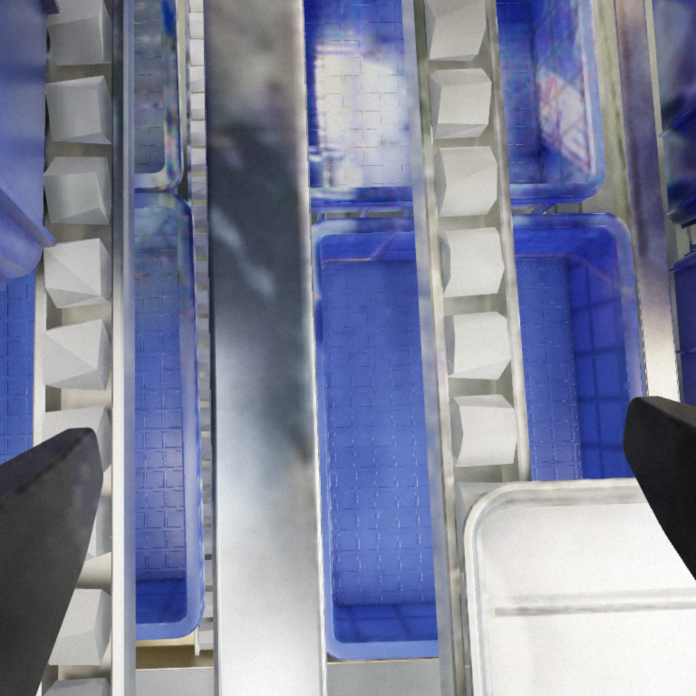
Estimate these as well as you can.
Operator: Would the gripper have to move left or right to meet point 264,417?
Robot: left
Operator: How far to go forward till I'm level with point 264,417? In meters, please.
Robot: 0.132 m
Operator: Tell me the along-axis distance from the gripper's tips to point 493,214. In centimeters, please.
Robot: 21.4 cm
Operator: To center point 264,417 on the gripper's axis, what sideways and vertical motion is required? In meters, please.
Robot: 0.021 m to the left / 0.065 m down
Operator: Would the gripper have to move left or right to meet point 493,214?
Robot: right
